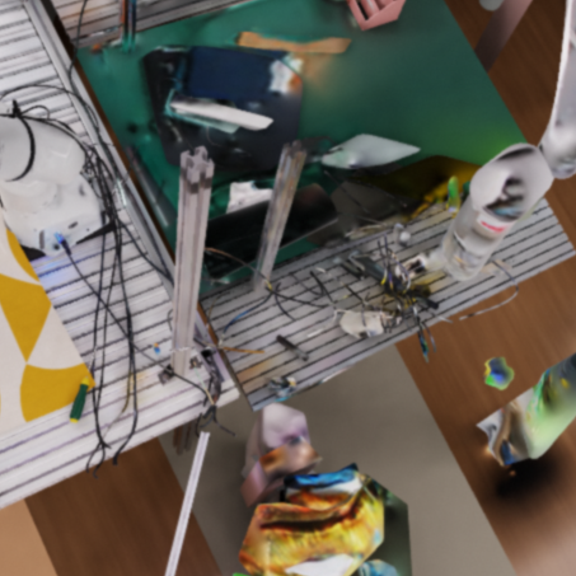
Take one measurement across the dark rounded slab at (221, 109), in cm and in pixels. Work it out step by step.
Actual size ~ 35.8 cm
Edge pixels: (151, 101), (299, 118)
Size in the image = sqrt((299 - 151)**2 + (118 - 101)**2) = 149 px
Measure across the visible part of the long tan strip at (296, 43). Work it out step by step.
Actual size ~ 31.0 cm
Edge pixels: (227, 39), (348, 46)
Size in the image = sqrt((348 - 227)**2 + (46 - 39)**2) = 121 px
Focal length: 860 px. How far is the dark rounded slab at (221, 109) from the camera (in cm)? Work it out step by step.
Distance from the camera = focal length * actual size / size in the image = 860 * 35.8 / 149 = 206.6 cm
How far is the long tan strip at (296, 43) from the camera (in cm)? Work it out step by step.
Distance from the camera = focal length * actual size / size in the image = 860 * 31.0 / 121 = 220.3 cm
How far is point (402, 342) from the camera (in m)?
2.781
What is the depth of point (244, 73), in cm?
212.1
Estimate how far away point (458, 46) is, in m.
2.303
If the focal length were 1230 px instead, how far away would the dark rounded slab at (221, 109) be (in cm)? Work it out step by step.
Distance from the camera = focal length * actual size / size in the image = 1230 * 35.8 / 149 = 295.5 cm
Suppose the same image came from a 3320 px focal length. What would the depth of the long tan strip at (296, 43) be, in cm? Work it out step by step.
Distance from the camera = focal length * actual size / size in the image = 3320 * 31.0 / 121 = 850.6 cm
